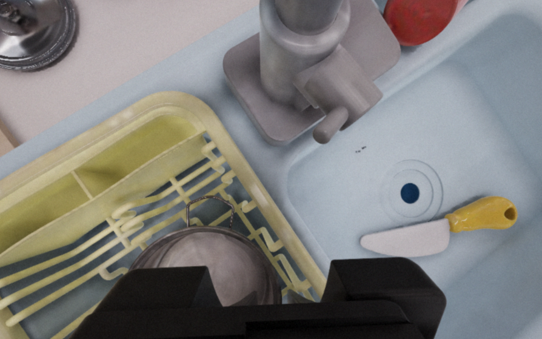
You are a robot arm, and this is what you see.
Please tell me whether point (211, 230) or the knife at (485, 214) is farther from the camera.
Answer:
knife at (485, 214)
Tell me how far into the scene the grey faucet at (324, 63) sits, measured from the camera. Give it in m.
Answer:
0.066
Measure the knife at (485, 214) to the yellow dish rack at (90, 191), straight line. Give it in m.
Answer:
0.273
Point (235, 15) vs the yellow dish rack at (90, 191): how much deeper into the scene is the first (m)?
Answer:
0.120
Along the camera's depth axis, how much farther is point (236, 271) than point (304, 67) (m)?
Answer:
0.092
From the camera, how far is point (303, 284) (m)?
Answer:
0.109
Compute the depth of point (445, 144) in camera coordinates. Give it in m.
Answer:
0.193
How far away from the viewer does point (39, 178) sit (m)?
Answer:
0.100
